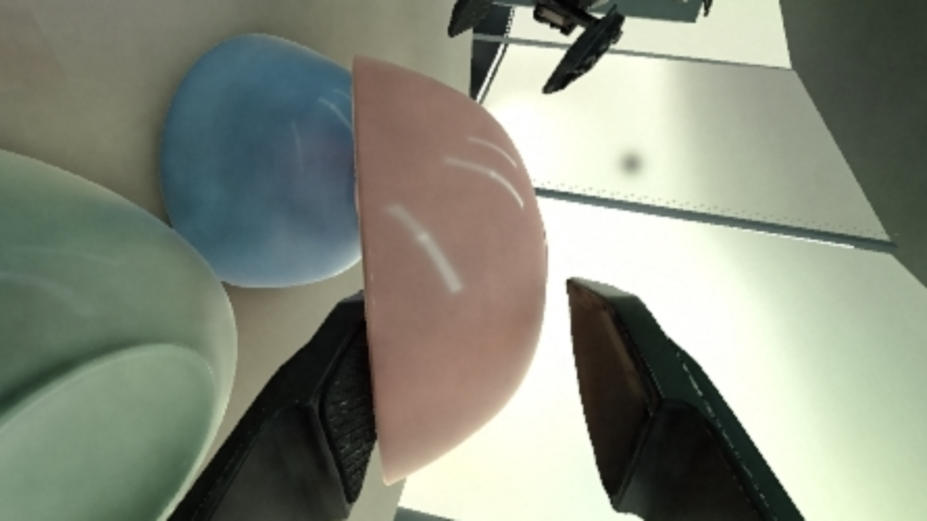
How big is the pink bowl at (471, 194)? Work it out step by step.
Physical size: about 8.9 cm
Edges: (442, 83), (467, 439)
Size in the image = sqrt((467 - 442)^2 + (439 - 83)^2) = 357 px
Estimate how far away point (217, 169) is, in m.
0.132
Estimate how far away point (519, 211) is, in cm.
8.3
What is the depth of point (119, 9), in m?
0.112
